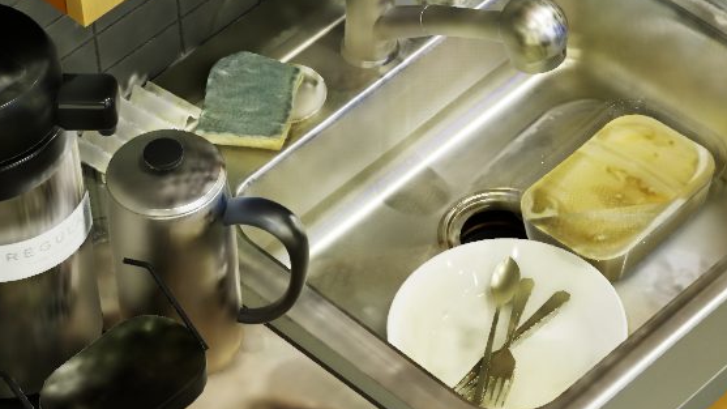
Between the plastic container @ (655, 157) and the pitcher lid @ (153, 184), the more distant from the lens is the plastic container.
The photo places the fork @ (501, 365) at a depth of 272 cm.
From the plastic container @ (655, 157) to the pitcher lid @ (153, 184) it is 62 cm.
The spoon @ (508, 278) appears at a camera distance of 279 cm.
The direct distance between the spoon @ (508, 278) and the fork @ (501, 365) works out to 11 cm.
